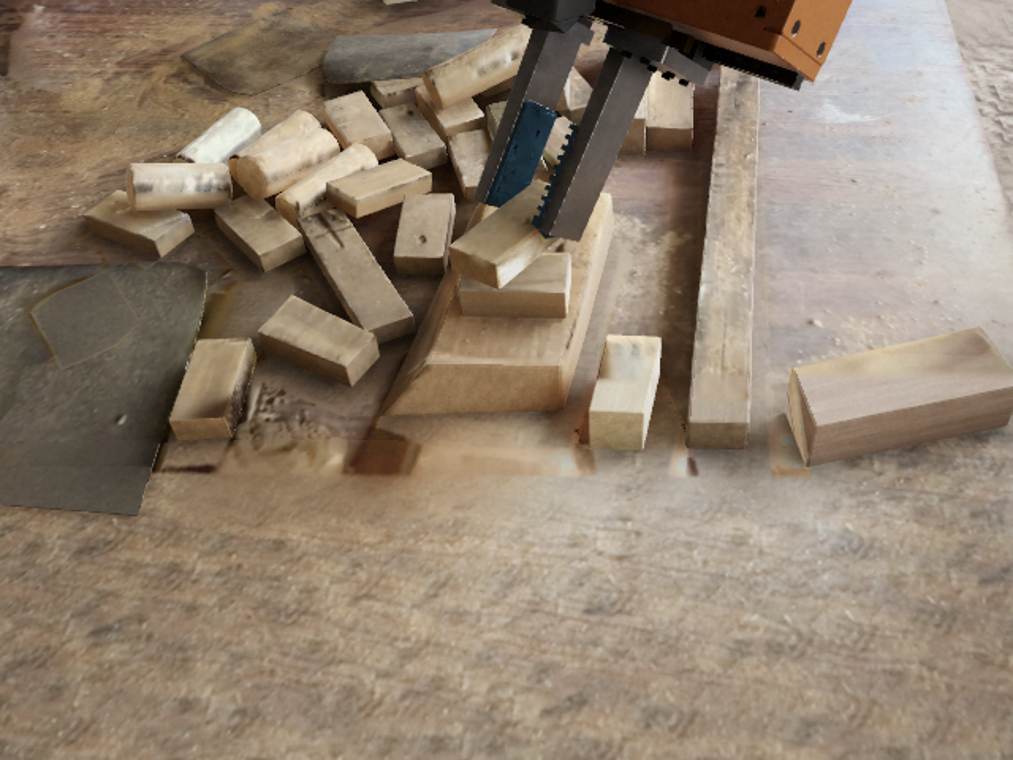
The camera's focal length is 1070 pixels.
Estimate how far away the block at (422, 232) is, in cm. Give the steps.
True size ≈ 2.6 cm
Edges: (397, 229), (450, 237)
Size in the image = √((450 - 397)² + (237 - 229)²) = 54 px
Depth = focal length · true size / size in the image = 1070 · 2.6 / 54 = 51.5 cm
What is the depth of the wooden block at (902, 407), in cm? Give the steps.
True size ≈ 3.8 cm
Edges: (889, 346), (911, 446)
Size in the image = √((911 - 889)² + (446 - 346)²) = 102 px
Depth = focal length · true size / size in the image = 1070 · 3.8 / 102 = 39.9 cm
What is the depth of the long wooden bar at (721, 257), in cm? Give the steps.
True size ≈ 2.2 cm
Edges: (702, 256), (754, 259)
Size in the image = √((754 - 702)² + (259 - 256)²) = 52 px
Depth = focal length · true size / size in the image = 1070 · 2.2 / 52 = 45.3 cm
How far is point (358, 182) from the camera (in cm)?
51.0
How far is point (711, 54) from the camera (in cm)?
38.6
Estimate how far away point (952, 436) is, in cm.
40.1
